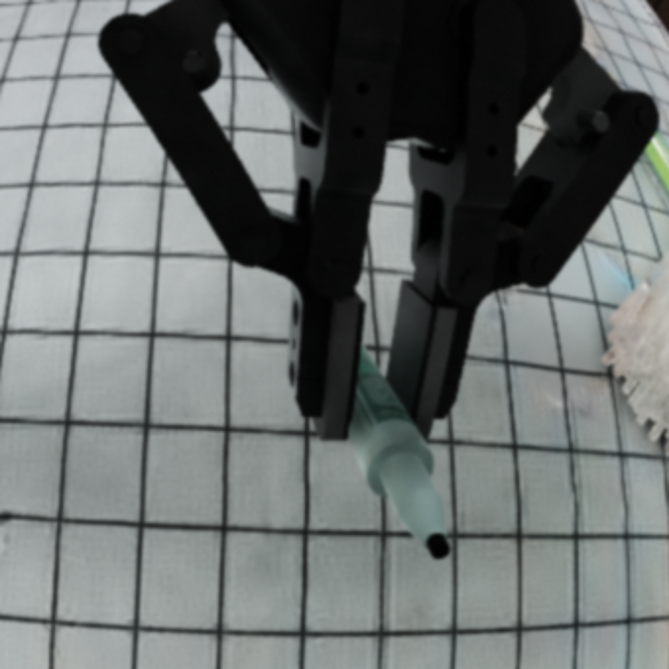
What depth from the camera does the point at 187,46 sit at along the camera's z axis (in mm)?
116

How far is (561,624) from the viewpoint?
28.0 cm

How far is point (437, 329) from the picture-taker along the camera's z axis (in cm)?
14.4

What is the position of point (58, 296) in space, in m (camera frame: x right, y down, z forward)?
(-0.136, -0.023, 0.285)

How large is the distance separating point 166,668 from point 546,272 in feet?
0.707

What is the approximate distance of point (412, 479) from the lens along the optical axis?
12.3cm

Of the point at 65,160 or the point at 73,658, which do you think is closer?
the point at 73,658

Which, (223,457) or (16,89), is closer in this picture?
(223,457)

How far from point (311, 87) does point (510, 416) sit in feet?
0.783

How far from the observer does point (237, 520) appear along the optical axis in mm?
261

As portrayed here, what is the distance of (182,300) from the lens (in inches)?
11.77

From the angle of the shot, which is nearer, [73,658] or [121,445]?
[73,658]

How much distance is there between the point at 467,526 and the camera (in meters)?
0.287

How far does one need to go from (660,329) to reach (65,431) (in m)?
0.321

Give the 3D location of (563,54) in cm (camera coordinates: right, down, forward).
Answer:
(5.5, -6.5, 12.7)

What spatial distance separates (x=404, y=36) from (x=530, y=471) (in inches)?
9.65

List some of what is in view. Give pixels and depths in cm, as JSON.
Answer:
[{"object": "pen", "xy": [376, 427], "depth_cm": 13.8}]

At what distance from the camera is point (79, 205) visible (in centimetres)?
30.9
